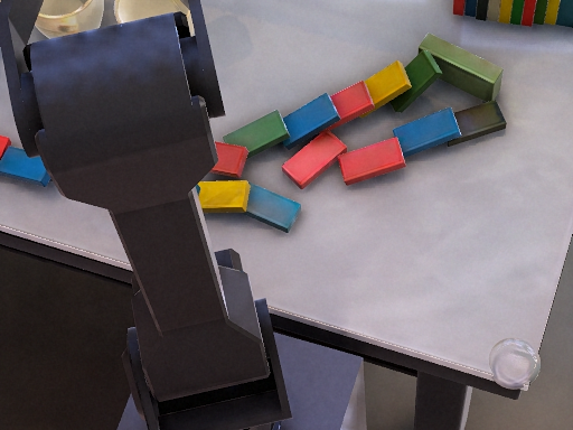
1. Estimate depth: the point at (60, 240). (Unit: meters)
0.934 meters.
2. Give me the range from the camera to the yellow block at (222, 202). (Unit: meters)
0.921 meters.
3. Along the viewing direction, how far away is the dark block at (477, 127)? (Unit: meters)
0.940 meters.
4. Depth of the long green block at (462, 74) from the viewer? (Unit: meters)
0.942 meters.
5. Distance of the point at (451, 169) from the lens? (Unit: meters)
0.936 meters.
